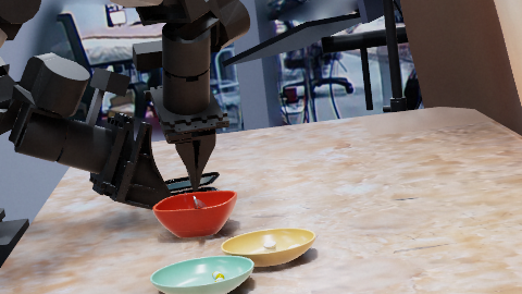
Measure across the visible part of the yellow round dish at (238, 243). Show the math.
Actual size ~ 9.3 cm
Edge pixels: (223, 253), (314, 241)
Size in the image = sqrt((314 - 223)**2 + (253 - 241)**2) = 92 px
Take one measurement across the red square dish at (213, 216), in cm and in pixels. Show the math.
Actual size ~ 8.5 cm
Edge pixels: (156, 217), (231, 212)
Size in the image = sqrt((231 - 156)**2 + (217 - 212)**2) = 75 px
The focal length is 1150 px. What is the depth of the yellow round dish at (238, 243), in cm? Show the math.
Distance from the camera = focal length * actual size / size in the image = 1150 * 9.3 / 92 = 116.2 cm
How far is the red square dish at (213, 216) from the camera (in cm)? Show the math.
Distance from the camera = focal length * actual size / size in the image = 1150 * 8.5 / 75 = 130.3 cm
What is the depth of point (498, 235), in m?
1.180
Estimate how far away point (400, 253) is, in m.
1.154
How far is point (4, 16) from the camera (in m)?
1.102
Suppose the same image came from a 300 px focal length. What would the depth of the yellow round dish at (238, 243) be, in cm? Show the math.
Distance from the camera = focal length * actual size / size in the image = 300 * 9.3 / 92 = 30.3 cm
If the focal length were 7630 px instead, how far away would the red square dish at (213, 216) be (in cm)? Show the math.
Distance from the camera = focal length * actual size / size in the image = 7630 * 8.5 / 75 = 864.7 cm
